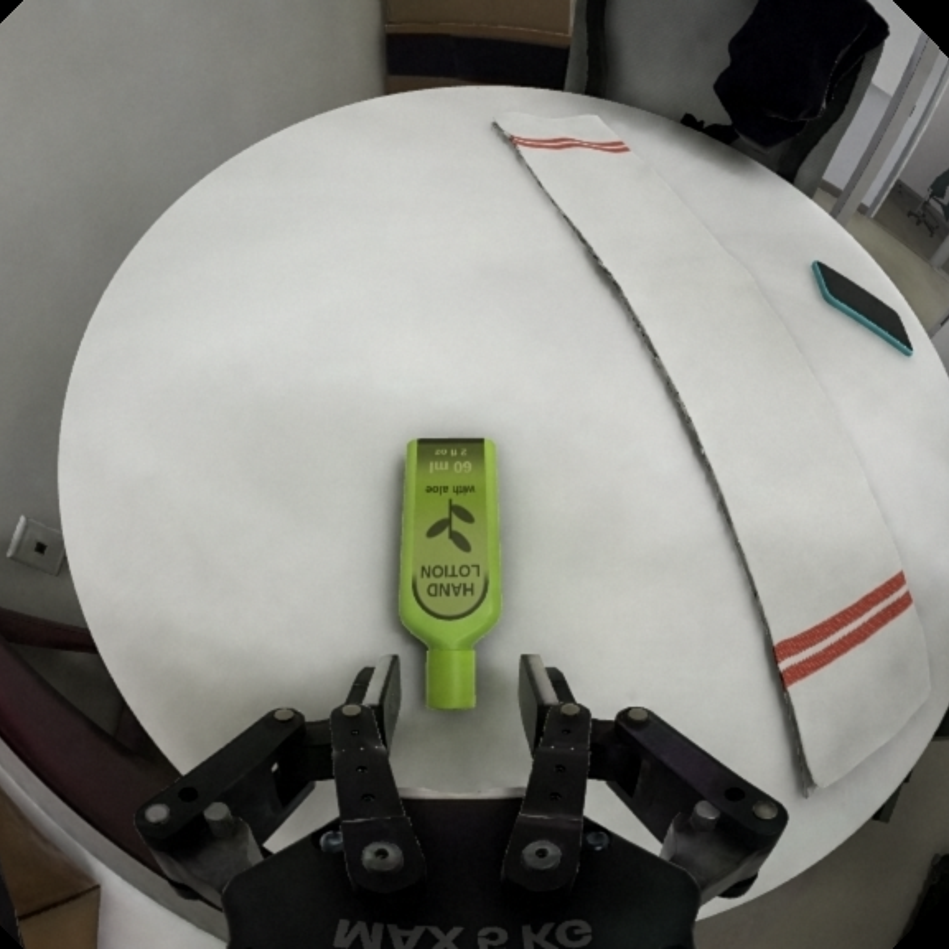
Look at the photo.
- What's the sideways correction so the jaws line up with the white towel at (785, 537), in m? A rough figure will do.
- Should be 0.18 metres to the right.
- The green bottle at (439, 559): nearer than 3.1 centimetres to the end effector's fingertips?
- No
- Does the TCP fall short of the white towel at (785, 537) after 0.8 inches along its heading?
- Yes
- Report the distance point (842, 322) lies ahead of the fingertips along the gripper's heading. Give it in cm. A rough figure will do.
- Around 15 centimetres to go.
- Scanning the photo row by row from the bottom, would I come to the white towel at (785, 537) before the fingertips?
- No.
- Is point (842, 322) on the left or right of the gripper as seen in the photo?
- That's right.
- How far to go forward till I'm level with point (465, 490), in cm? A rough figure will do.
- Around 4 centimetres forward.
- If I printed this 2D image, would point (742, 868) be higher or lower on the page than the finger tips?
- In the 2D image, point (742, 868) appears lower than the finger tips.
